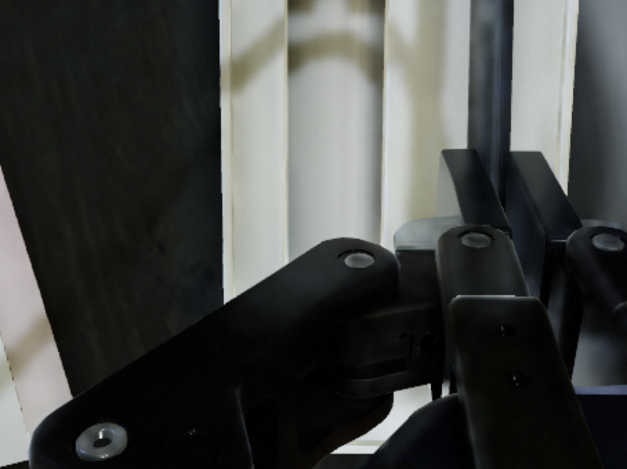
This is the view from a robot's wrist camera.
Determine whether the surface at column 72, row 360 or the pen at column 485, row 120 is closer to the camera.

the pen at column 485, row 120

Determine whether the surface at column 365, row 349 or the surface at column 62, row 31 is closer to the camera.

the surface at column 365, row 349

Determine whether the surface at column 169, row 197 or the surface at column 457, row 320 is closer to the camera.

the surface at column 457, row 320

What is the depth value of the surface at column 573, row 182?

239 mm

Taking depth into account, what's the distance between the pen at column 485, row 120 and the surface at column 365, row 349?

63 mm

